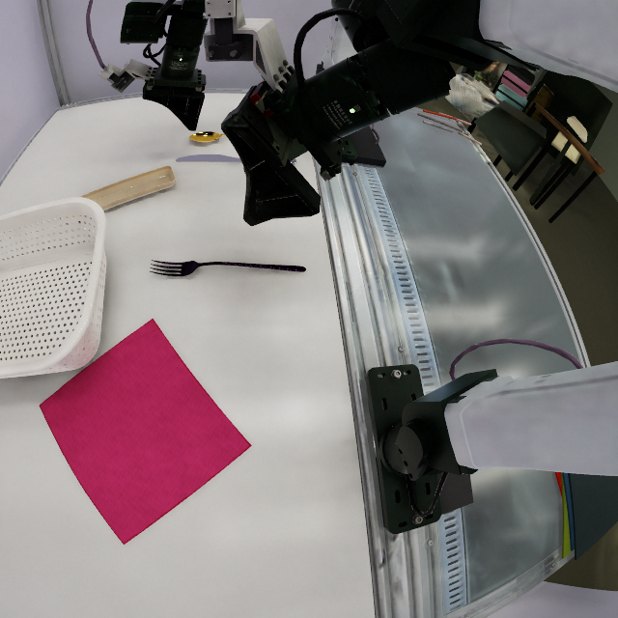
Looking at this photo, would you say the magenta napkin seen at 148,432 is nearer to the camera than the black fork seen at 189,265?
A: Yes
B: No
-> A
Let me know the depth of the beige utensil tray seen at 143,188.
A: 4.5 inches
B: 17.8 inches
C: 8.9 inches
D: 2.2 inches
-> B
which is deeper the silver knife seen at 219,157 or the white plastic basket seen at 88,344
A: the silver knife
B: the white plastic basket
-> A
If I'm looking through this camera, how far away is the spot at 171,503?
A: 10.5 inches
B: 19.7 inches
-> A
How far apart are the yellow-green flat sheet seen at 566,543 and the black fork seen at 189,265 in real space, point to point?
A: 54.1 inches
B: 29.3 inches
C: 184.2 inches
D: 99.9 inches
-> B
